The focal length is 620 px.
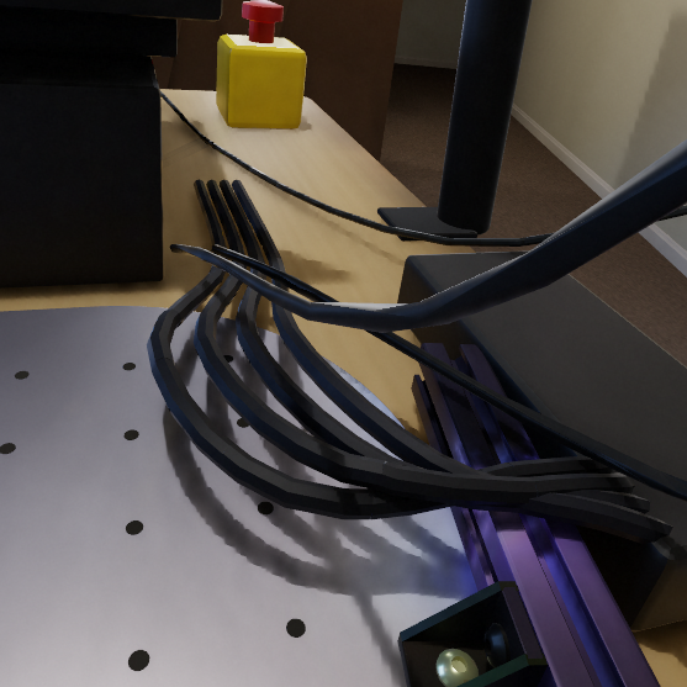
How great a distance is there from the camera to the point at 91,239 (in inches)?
11.66

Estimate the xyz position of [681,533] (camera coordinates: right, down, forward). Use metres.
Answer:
(0.092, 0.051, 0.182)

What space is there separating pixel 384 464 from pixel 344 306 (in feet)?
0.188

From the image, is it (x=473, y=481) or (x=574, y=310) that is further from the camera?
(x=574, y=310)

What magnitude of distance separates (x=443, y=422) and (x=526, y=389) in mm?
33

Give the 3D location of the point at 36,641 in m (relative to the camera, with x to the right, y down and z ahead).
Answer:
(-0.077, 0.074, 0.161)

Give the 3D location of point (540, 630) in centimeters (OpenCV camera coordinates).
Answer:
(4.6, 6.6, 15.6)

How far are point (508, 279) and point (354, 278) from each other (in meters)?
0.279

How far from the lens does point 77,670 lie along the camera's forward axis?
157mm

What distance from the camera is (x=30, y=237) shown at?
0.939ft

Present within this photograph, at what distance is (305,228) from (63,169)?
16.5 cm

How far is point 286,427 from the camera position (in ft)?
0.591

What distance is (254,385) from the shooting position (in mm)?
254

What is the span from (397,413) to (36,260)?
0.616 ft

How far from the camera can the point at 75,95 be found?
0.841ft

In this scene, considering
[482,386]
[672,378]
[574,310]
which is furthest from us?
[574,310]

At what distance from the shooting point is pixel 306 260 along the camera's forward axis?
36.4 cm

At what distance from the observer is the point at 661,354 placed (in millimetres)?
259

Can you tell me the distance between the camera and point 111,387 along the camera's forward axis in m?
0.241

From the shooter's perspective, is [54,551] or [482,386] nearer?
[54,551]

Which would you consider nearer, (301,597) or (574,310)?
(301,597)

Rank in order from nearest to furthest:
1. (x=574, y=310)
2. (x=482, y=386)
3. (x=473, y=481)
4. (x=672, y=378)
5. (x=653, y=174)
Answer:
(x=653, y=174), (x=473, y=481), (x=482, y=386), (x=672, y=378), (x=574, y=310)

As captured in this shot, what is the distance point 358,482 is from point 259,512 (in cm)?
4.6
